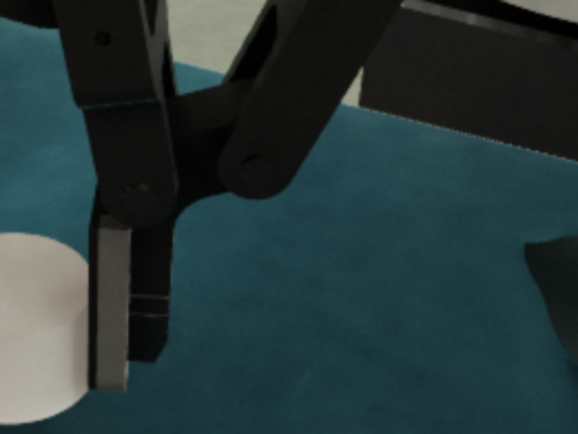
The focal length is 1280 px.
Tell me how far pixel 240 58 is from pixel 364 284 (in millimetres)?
112

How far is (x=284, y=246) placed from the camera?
1.051 feet

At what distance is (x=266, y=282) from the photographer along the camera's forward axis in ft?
1.005

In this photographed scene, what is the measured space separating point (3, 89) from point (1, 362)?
18.1cm

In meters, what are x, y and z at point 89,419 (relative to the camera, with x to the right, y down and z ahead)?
(-0.041, 0.041, 0.259)

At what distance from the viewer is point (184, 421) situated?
26.1 cm

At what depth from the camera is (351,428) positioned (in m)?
0.265

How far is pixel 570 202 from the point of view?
0.351 meters

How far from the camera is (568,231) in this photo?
0.338 meters

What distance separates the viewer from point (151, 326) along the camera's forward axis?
22.1 centimetres

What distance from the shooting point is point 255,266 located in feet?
1.022

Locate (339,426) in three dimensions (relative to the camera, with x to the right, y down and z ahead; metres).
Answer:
(0.010, 0.043, 0.265)

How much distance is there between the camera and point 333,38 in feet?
0.609

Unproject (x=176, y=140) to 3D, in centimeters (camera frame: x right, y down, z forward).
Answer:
(-1.8, -1.2, 20.0)
